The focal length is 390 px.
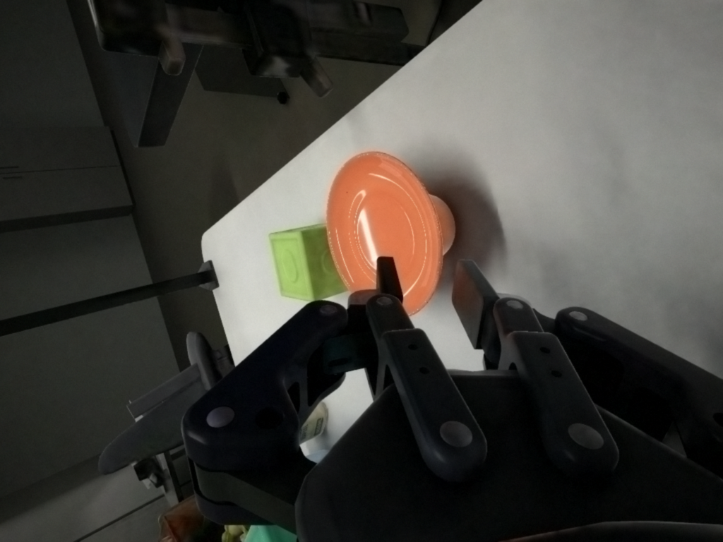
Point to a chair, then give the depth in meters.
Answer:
[152, 432], 1.724 meters

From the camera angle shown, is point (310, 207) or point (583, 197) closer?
point (583, 197)

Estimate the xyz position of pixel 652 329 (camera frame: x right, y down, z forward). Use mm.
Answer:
(129, 26, 172)

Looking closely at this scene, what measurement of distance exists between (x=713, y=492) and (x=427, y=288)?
0.143 meters

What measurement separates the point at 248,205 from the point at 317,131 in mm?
1046

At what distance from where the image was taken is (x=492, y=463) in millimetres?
75

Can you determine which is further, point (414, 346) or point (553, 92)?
point (553, 92)

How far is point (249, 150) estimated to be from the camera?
1.880 m

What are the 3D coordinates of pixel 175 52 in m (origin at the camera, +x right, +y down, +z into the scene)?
(-0.099, -0.116, 0.205)

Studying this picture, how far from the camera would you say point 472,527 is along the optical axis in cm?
6.4

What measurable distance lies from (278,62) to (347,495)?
0.828 ft

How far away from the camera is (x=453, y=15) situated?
90.7cm

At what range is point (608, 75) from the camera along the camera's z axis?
162 millimetres

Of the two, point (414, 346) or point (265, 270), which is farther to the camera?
point (265, 270)

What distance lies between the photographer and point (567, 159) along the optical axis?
7.18 inches

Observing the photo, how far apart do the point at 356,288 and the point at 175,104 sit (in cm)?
21.6

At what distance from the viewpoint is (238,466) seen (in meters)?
0.077

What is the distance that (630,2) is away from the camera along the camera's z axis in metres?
0.151
